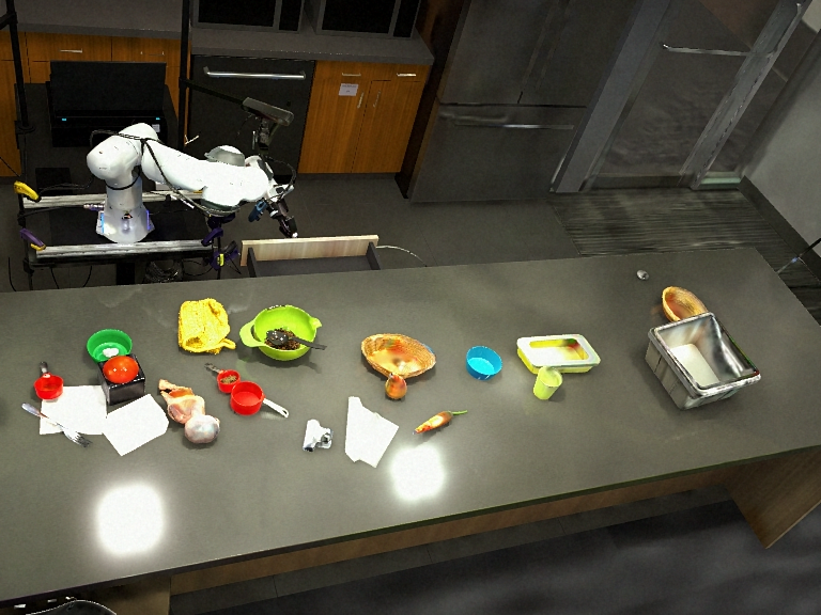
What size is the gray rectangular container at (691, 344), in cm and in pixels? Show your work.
True span ≈ 30.8 cm
Edge pixels: (671, 322), (724, 398)
Span in pixels = √((724 - 671)² + (398 - 322)²) = 93 px
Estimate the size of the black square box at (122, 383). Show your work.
True span ≈ 12.8 cm
Edge pixels: (114, 356), (128, 400)
Span in pixels = √((128 - 114)² + (400 - 356)²) = 46 px
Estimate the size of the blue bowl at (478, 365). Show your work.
True span ≈ 11.5 cm
Edge pixels: (469, 350), (494, 375)
Span in pixels = √((494 - 469)² + (375 - 350)²) = 35 px
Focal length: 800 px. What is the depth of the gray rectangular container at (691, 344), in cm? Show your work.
Distance = focal length × true span / span in pixels = 800 × 30.8 / 93 = 264.9 cm
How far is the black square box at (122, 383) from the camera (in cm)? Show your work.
Distance = focal length × true span / span in pixels = 800 × 12.8 / 46 = 222.6 cm
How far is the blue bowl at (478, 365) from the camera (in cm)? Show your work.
Distance = focal length × true span / span in pixels = 800 × 11.5 / 35 = 262.9 cm
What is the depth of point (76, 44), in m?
3.517
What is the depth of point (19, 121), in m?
3.036
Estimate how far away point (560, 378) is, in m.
2.561
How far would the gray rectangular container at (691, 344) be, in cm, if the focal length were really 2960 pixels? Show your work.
Distance = focal length × true span / span in pixels = 2960 × 30.8 / 93 = 980.3 cm
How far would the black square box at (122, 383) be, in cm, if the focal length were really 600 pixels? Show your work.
Distance = focal length × true span / span in pixels = 600 × 12.8 / 46 = 167.0 cm
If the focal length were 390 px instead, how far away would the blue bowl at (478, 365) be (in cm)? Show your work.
Distance = focal length × true span / span in pixels = 390 × 11.5 / 35 = 128.1 cm
